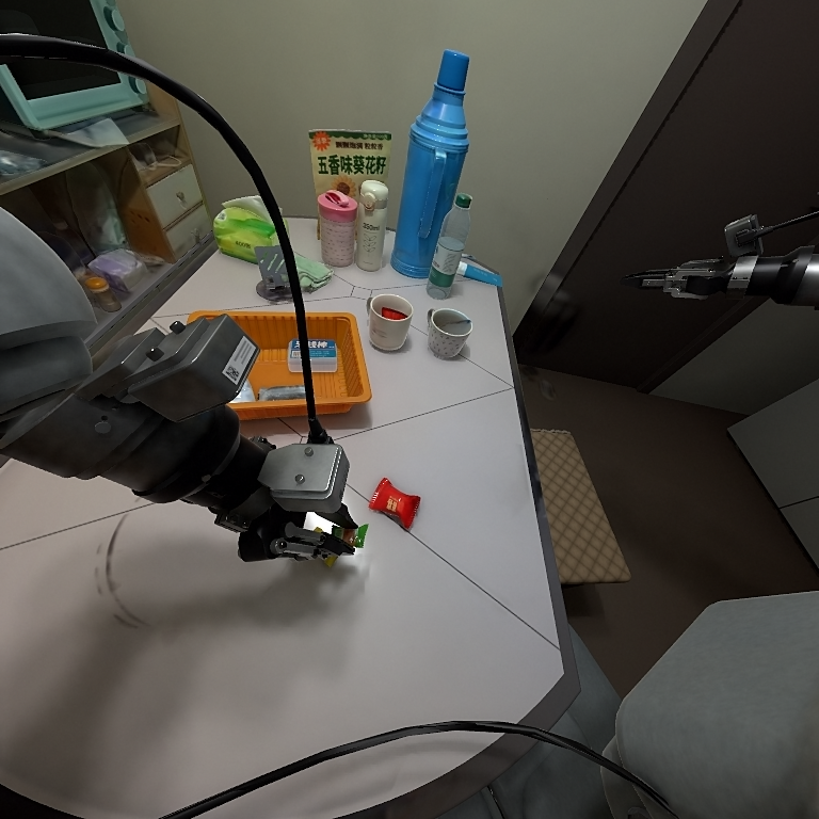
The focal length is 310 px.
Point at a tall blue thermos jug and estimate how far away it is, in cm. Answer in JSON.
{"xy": [436, 174], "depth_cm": 58.4}
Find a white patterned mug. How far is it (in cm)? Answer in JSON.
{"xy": [440, 335], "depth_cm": 57.8}
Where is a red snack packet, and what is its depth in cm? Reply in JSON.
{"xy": [383, 498], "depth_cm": 41.1}
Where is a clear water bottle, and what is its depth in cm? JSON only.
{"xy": [446, 255], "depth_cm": 66.2}
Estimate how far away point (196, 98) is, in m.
0.111
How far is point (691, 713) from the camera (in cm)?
19.4
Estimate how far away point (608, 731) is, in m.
0.656
